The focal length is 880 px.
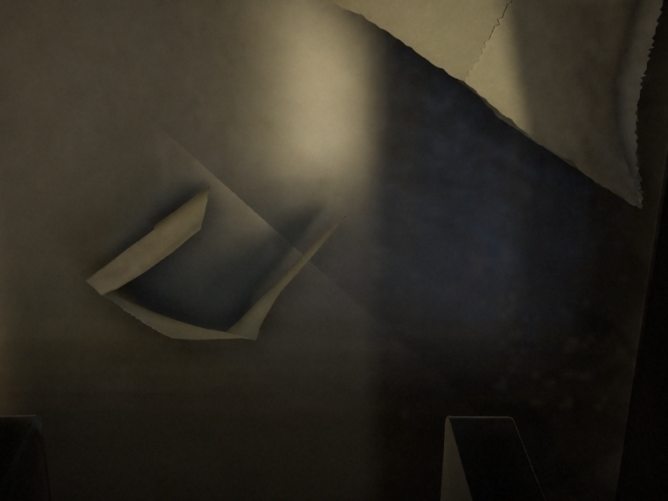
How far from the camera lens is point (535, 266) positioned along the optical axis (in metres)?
0.310

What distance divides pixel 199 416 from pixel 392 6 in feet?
0.588

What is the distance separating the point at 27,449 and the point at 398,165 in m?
0.216

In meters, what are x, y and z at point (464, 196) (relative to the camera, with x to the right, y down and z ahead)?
(0.044, -0.018, 0.300)

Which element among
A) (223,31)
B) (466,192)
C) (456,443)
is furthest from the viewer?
(466,192)

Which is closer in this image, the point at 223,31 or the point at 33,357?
the point at 223,31

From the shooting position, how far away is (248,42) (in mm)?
280

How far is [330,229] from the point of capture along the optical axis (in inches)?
11.55

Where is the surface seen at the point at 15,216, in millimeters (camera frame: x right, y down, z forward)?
(-111, -12, 303)

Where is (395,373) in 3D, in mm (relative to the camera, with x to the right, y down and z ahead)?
(23, 46, 328)

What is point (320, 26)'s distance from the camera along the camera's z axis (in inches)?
10.94

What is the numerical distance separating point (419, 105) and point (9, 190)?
0.469 feet

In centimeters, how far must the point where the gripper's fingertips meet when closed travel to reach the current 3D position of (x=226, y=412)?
23.4

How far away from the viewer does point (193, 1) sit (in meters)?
0.275

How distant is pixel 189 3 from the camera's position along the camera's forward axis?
27.6 cm

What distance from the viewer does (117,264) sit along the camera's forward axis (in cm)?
28.8

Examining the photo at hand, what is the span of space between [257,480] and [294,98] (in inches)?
6.03

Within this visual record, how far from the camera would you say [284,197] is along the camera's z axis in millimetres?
301

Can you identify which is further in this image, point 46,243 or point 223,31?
point 46,243

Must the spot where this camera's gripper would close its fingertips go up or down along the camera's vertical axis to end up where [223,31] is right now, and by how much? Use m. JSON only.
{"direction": "up", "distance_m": 0.097}

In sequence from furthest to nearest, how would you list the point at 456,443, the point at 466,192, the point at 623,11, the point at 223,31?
1. the point at 466,192
2. the point at 223,31
3. the point at 623,11
4. the point at 456,443

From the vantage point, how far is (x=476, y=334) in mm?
321

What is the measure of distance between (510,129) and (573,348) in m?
0.087

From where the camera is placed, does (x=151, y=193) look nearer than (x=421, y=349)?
Yes

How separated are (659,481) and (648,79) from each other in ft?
0.447

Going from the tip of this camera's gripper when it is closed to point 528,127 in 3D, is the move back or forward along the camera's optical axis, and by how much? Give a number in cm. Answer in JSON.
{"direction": "forward", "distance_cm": 12.5}

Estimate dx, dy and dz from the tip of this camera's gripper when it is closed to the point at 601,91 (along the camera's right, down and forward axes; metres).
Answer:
(0.082, -0.070, 0.133)
